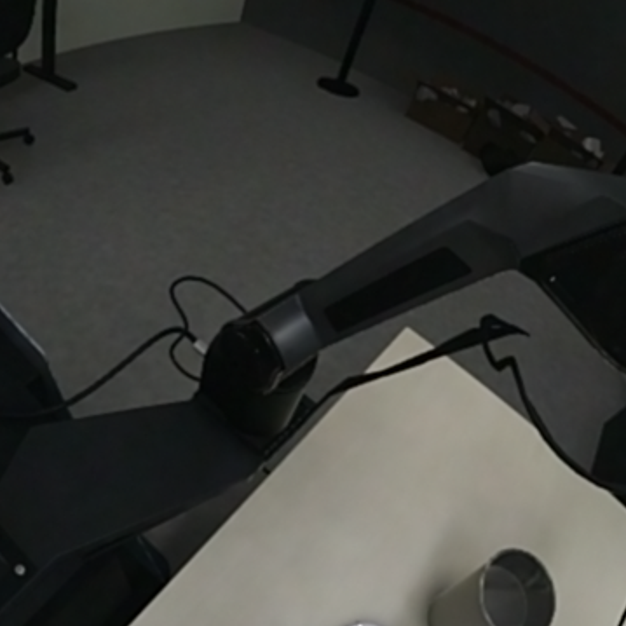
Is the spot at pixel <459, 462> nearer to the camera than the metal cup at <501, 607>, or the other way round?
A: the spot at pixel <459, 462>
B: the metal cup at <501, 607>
B
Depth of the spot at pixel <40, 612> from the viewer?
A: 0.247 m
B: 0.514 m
B
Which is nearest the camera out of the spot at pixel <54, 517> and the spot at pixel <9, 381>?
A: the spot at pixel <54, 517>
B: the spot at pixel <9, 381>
A
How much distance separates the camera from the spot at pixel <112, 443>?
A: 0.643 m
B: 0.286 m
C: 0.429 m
C
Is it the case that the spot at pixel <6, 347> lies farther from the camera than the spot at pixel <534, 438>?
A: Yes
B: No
B
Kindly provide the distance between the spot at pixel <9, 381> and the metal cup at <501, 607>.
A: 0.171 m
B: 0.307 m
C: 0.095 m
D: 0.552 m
D
